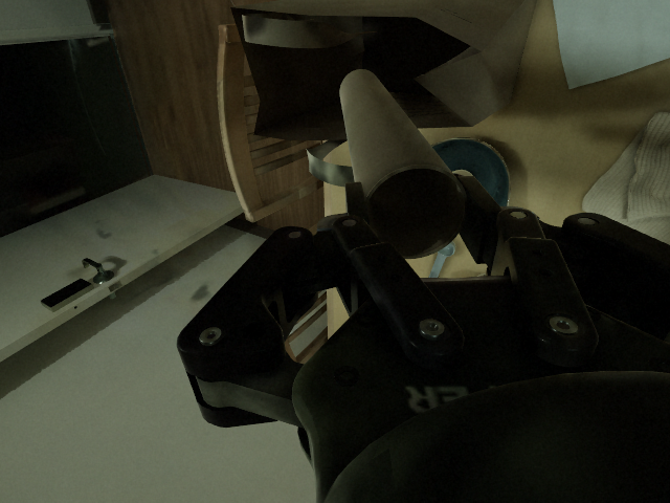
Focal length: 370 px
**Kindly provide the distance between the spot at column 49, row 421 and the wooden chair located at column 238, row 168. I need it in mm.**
1120 millimetres

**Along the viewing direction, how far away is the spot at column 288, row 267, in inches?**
4.4 inches

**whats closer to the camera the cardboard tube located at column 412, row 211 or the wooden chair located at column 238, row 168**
The cardboard tube

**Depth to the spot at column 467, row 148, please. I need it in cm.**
72.9 centimetres

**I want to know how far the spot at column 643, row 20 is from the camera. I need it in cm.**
54.1 centimetres

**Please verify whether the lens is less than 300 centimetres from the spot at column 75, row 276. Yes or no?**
Yes

